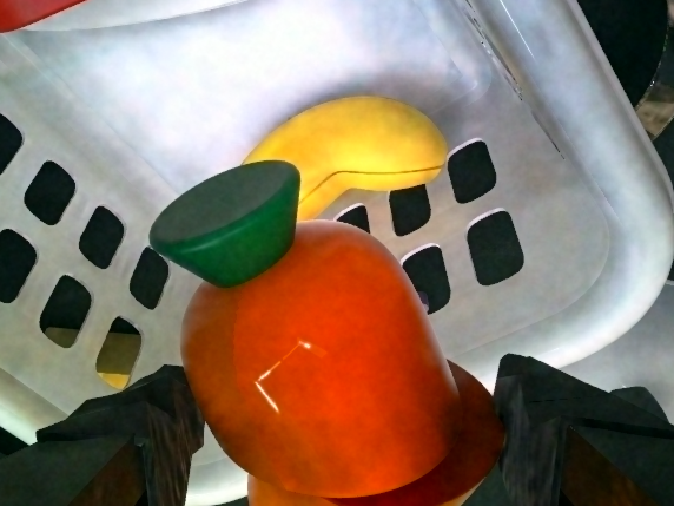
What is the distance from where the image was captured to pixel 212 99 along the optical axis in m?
0.281

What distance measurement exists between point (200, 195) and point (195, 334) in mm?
19

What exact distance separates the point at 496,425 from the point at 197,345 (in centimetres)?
4.7

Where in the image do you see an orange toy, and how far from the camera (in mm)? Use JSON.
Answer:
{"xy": [350, 357], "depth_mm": 94}

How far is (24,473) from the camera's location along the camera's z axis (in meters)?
0.082

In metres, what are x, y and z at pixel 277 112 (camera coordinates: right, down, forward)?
(-0.022, -0.053, 0.285)

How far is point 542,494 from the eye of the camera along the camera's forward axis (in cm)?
9.8

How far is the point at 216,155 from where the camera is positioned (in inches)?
11.71

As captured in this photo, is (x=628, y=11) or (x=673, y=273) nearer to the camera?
(x=628, y=11)

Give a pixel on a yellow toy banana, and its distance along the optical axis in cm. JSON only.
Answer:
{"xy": [332, 145], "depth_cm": 25.9}

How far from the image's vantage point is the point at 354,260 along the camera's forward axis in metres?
0.098

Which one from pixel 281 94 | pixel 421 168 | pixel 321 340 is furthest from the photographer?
pixel 281 94

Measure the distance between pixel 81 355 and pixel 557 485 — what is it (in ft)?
0.642

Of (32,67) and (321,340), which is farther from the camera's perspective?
(32,67)

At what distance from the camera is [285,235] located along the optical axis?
0.097m

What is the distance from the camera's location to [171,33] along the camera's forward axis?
0.264m

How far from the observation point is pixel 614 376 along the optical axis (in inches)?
11.97

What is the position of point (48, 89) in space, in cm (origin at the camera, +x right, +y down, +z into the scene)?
(-10.7, -6.1, 27.9)

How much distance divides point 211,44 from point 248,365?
0.197 m
